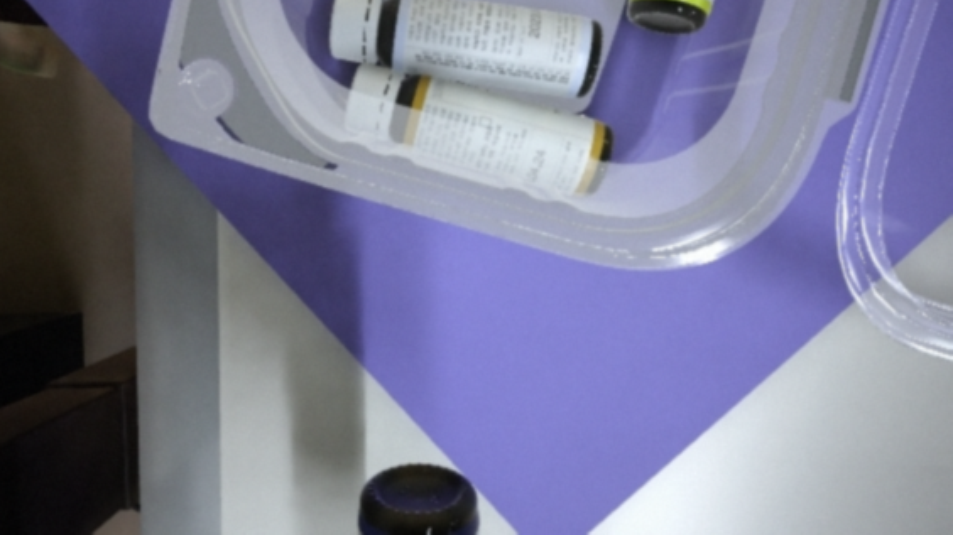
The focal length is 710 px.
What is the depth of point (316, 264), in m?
0.233
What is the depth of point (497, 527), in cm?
23.6
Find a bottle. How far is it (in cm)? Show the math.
Position in the image: (362, 26)
Opposite edges: (331, 20), (599, 60)
Span in pixels = √((599 - 331)² + (60 - 20)²) = 271 px
True span ≈ 7.8 cm
Depth = focal length × true span / span in pixels = 710 × 7.8 / 271 = 20.4 cm
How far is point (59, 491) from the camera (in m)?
0.417
